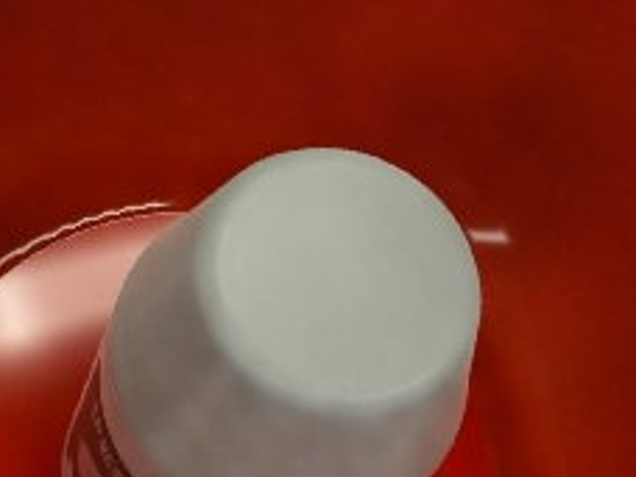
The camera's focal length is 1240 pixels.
* **deeper object, the light grey container located at (294, 453) vs the surface at (324, 140):** the surface at (324, 140)
* **straight-line distance the surface at (603, 271) to the light grey container located at (294, 453):** 8 centimetres
* **the surface at (280, 138) depth from viewpoint:** 19 centimetres
